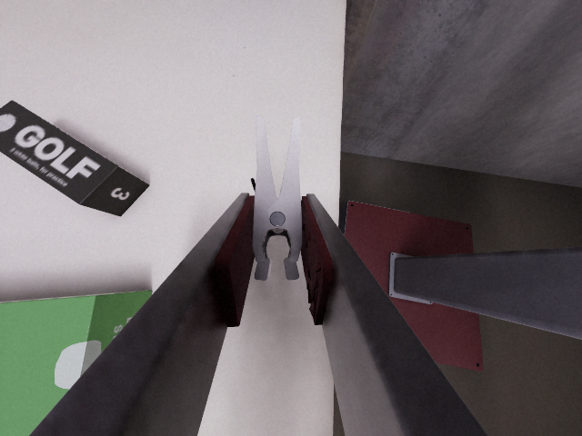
If I drew a straight line from the white clip at (x=280, y=213) to the black packet at (x=92, y=185), how long would it be? Give it in metres. A rough figure will do. Answer: 0.18
The point at (x=289, y=410) vs the white clip at (x=280, y=213): how much deeper into the scene is the first? Give it in metres. A rough figure will do. Answer: 0.08
Tell me how far into the scene the point at (x=442, y=233) sits, measured from the camera. Give it in metres. A rough figure will do. Answer: 0.79
Say how much deeper the point at (x=349, y=70) sits than the black packet at (x=92, y=185). Give it in metres. A rough figure will do. Answer: 0.61
